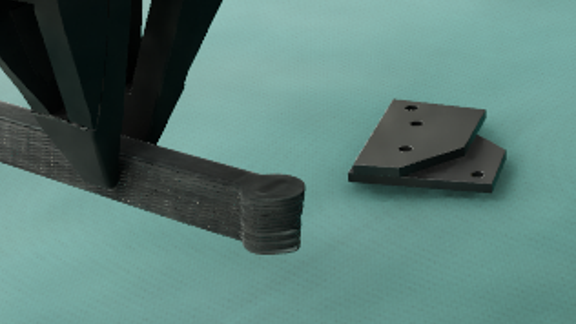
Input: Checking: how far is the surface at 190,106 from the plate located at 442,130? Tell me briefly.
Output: Looks like 12.4 cm.
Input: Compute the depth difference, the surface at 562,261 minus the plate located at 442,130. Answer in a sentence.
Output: That's about -7.1 cm.
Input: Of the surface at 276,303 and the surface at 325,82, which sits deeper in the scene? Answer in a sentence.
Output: The farther one is the surface at 325,82.
